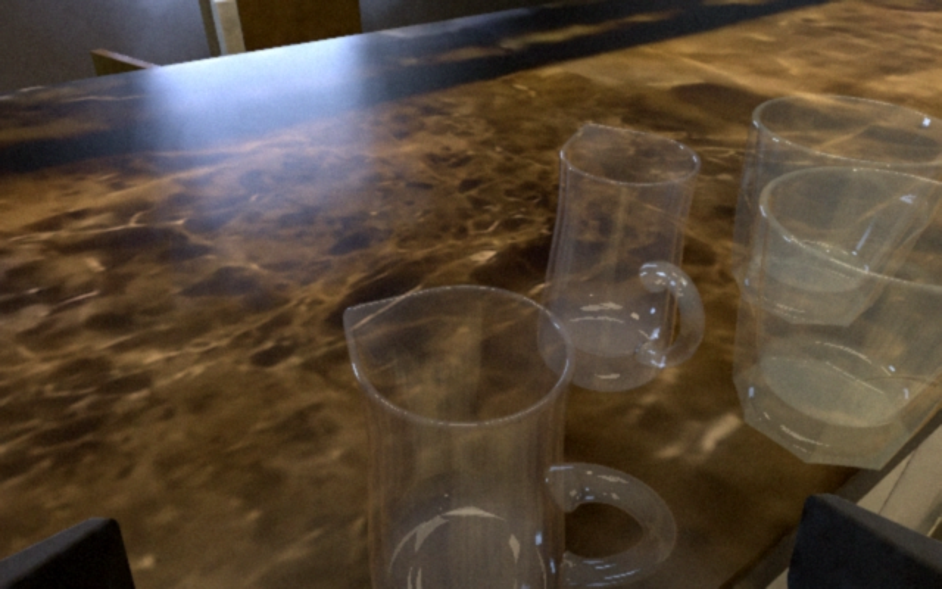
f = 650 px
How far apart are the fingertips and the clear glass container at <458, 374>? 9 centimetres
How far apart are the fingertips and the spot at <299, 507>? 15 centimetres
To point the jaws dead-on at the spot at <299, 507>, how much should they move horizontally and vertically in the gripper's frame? 5 centimetres left / 9 centimetres down
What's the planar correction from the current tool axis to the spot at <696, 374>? 9 centimetres right / 7 centimetres down
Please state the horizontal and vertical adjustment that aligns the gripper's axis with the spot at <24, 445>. 16 centimetres left / 8 centimetres down
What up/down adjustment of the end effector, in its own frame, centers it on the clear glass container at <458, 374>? 3 centimetres down
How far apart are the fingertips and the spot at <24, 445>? 22 centimetres
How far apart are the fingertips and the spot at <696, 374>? 21 centimetres
